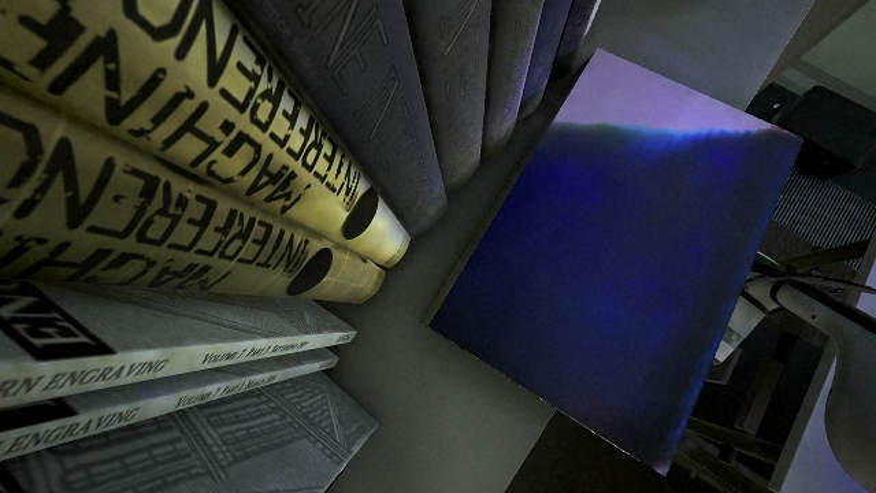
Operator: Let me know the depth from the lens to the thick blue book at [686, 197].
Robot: 9.0 inches
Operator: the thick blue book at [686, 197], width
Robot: 5.8 inches
